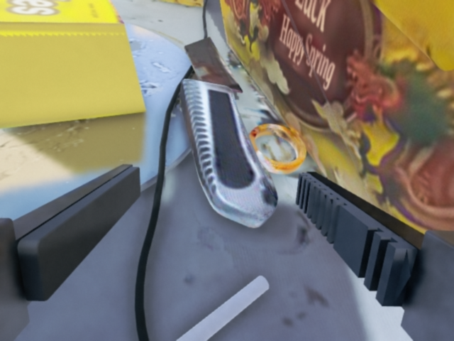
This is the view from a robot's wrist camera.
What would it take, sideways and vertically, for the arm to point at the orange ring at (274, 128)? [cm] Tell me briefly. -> 4.5 cm right and 1.3 cm up, roughly.
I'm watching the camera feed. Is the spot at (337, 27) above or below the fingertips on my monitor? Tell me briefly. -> The spot at (337, 27) appears above the fingertips in the photo.
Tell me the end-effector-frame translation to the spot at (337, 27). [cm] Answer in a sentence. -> The hand-frame displacement from the fingertips to the spot at (337, 27) is 6.0 cm right, 6.8 cm up and 4.6 cm forward.
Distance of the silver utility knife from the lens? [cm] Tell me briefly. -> About 16.3 cm.
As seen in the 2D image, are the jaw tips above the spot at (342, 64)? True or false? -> False.
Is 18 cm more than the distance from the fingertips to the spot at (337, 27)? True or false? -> True
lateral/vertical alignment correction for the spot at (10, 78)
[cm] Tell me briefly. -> 11.6 cm left and 4.5 cm up, roughly.
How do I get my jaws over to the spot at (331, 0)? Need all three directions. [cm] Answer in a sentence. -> 5.6 cm right, 8.0 cm up and 4.6 cm forward to get there.
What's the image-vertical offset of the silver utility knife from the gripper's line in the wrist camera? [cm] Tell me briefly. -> Around 1.1 cm up, I think.
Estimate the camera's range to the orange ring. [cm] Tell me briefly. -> Estimated at 20.0 cm.
